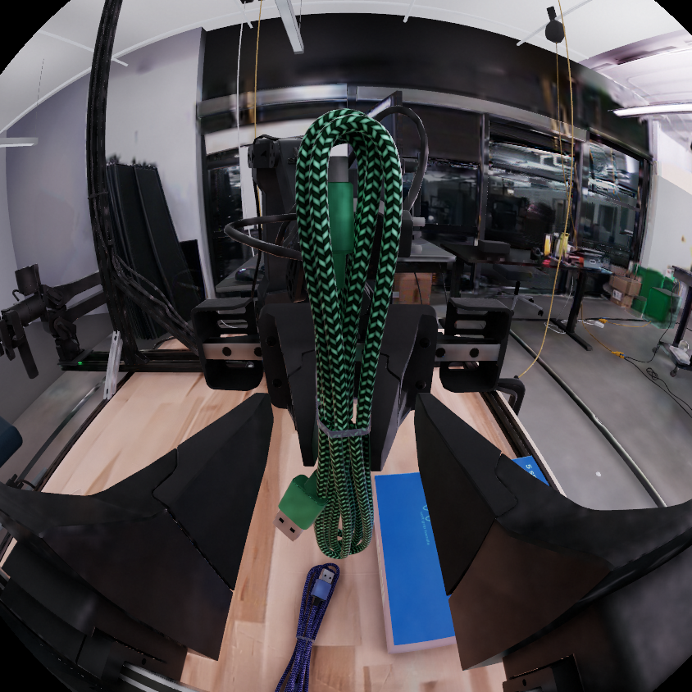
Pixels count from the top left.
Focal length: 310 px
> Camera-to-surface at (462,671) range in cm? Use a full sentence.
The surface at (462,671) appears at a camera distance of 14.5 cm.
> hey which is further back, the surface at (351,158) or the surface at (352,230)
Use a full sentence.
Comparing the surface at (351,158) with the surface at (352,230), the object at greater depth is the surface at (351,158).
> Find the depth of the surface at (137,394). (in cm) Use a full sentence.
The estimated depth of the surface at (137,394) from the camera is 52.5 cm.
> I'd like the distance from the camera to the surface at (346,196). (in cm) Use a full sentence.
The surface at (346,196) appears at a camera distance of 6.5 cm.
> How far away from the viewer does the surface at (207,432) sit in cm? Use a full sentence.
The estimated depth of the surface at (207,432) from the camera is 6.5 cm.
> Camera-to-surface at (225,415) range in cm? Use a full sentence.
The range from the camera to the surface at (225,415) is 7.4 cm.
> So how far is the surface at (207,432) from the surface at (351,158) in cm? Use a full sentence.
The estimated distance from the surface at (351,158) to the surface at (207,432) is 22.3 cm.
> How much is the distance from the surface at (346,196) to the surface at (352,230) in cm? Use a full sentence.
Measured point to point, the surface at (346,196) and the surface at (352,230) are 0.8 cm apart.
